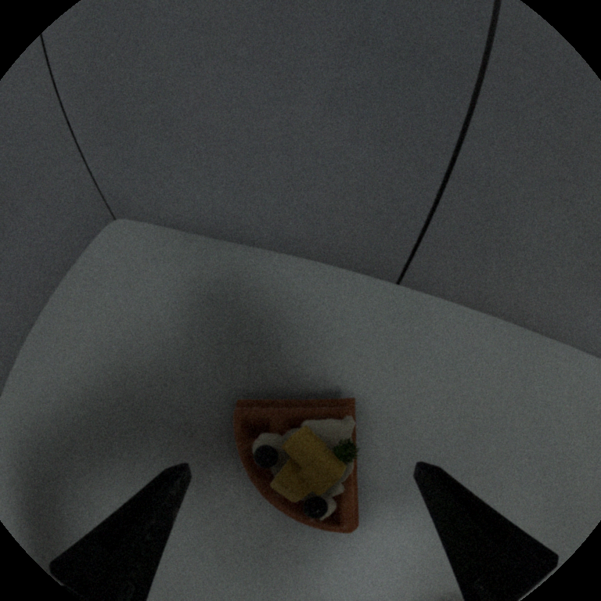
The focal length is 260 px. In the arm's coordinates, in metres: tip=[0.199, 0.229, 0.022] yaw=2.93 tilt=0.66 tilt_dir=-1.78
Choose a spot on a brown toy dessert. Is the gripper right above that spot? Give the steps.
Brown toy dessert: at (286, 444)
Where the gripper would land: (302, 472)
Error right in the picture ≈ -0.008 m
Error up in the picture ≈ 0.015 m
Picture right, in the arm's axes = (cos(yaw), sin(yaw)) = (cos(2.93), sin(2.93)) = (-0.978, 0.210)
Picture up, in the arm's axes = (-sin(yaw), cos(yaw)) = (-0.210, -0.978)
Move = error right * picture right + error up * picture up = -0.008 * (-0.978, 0.210) + 0.015 * (-0.210, -0.978) = (0.005, -0.016) m
New position = tip + move = (0.199, 0.229) + (0.005, -0.016) = (0.204, 0.213) m
Length of the move = sqrt(0.005^2 + (-0.016)^2) = 0.017 m
Lined up (within 0.02 m)? 0.017 < 0.02, so yes
